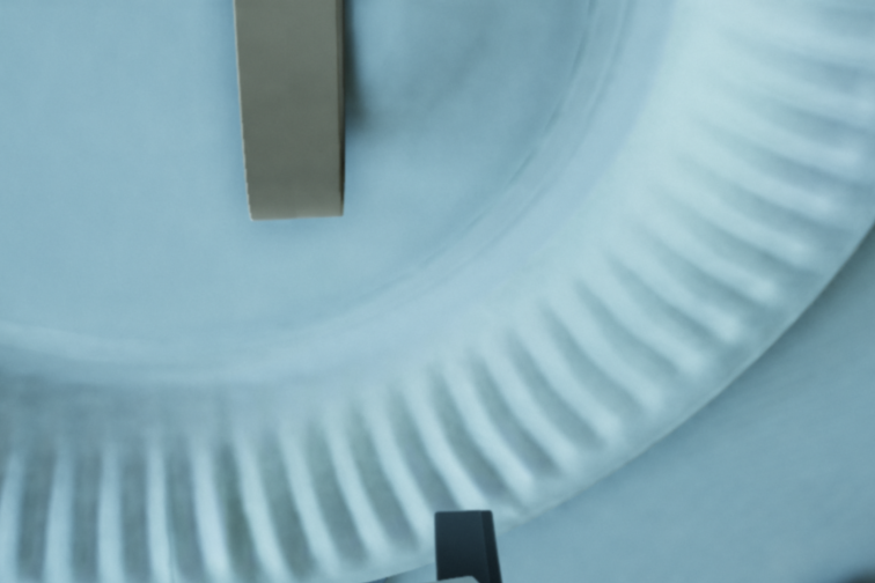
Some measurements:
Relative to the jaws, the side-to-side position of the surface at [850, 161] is 3 cm to the right.
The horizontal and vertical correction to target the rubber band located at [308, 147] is 5 cm to the left and 5 cm up.
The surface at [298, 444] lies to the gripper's left.
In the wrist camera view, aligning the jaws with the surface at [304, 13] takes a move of 5 cm to the left and 7 cm up.
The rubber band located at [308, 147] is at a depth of 18 cm.
